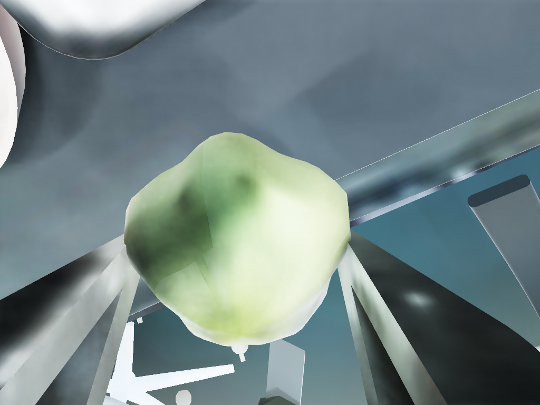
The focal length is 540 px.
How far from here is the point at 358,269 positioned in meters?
0.118

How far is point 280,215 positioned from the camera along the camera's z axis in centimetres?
11.8

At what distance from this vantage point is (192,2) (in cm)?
13.2

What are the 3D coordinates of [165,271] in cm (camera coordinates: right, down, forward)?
(-2.3, 1.5, 11.9)

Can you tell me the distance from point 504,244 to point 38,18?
26.21 inches

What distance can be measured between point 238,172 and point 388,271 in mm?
38

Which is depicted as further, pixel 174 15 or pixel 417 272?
pixel 174 15

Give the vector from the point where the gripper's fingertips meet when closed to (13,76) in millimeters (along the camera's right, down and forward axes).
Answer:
(-69, -46, 24)

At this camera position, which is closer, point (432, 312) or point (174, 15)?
point (432, 312)

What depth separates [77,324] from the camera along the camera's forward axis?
0.341 feet

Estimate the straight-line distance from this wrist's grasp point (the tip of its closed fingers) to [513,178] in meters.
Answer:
0.557

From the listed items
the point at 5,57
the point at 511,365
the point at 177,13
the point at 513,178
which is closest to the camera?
the point at 511,365

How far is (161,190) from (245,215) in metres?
0.025

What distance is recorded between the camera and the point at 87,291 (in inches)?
4.23

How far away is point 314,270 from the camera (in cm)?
11.9

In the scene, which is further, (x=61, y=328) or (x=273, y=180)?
(x=273, y=180)

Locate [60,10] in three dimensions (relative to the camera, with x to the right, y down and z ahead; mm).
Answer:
(-52, -47, 134)

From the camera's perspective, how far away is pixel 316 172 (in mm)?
131

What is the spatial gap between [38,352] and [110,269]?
1.22 inches

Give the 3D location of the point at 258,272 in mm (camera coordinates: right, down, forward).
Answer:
(-2, 15, 114)

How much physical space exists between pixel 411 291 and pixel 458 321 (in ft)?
0.040

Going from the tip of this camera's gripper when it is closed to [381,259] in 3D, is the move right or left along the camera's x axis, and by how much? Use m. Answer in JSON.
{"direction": "right", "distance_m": 0.032}

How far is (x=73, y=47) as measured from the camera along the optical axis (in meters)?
0.141

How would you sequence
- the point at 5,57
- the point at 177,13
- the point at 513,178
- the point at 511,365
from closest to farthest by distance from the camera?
the point at 511,365 → the point at 177,13 → the point at 5,57 → the point at 513,178

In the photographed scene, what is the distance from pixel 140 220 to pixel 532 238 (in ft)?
2.173

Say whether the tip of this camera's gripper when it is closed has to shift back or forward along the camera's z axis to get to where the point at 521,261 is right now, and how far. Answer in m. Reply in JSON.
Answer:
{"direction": "forward", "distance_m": 0.581}

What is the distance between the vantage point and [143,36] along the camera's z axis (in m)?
0.138
